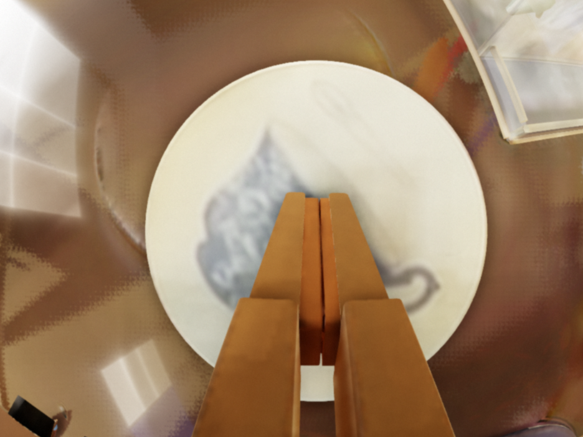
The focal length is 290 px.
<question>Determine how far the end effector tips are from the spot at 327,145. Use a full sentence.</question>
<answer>From the end effector fingertips to the spot at 327,145 it is 2.1 cm.</answer>
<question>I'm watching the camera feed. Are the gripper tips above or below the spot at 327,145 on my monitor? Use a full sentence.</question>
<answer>In the picture, the gripper tips are below the spot at 327,145.</answer>
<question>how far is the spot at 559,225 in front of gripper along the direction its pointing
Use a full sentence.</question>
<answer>Along the tool axis, the spot at 559,225 sits beyond the tool tip by 0.8 cm.</answer>
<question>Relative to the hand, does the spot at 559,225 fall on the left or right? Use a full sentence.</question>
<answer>Relative to the end effector, the spot at 559,225 falls on the right.</answer>
